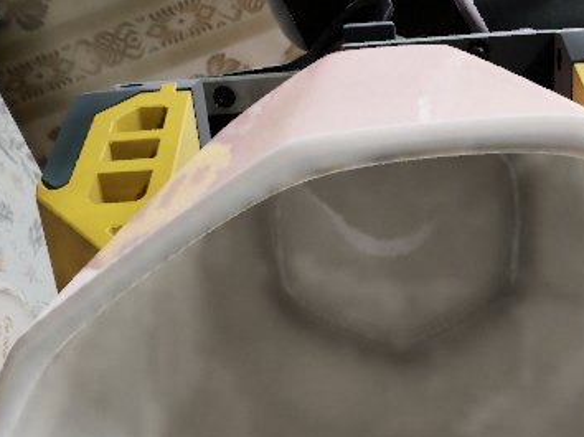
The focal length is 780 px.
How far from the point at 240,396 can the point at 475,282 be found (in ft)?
0.180

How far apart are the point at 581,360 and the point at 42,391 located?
0.331 feet

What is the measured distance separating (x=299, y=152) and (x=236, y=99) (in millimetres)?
156

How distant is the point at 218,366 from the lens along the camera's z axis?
0.452 feet

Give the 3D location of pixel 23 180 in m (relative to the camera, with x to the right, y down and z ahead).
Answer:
(-0.207, -0.029, 0.644)

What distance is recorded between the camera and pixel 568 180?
0.136 metres

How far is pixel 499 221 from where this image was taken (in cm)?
15.6

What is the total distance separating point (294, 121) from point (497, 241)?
106 mm

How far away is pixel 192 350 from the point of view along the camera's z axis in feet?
0.422

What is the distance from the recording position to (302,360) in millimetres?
158

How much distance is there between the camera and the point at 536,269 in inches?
6.06

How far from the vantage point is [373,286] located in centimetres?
16.1

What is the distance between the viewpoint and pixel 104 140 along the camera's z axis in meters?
0.161

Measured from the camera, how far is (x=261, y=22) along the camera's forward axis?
71.0 centimetres

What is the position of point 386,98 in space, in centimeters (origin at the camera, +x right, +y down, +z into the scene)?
(0.8, -1.0, 6.4)

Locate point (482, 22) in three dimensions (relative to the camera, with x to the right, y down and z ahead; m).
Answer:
(0.062, -0.064, 0.255)
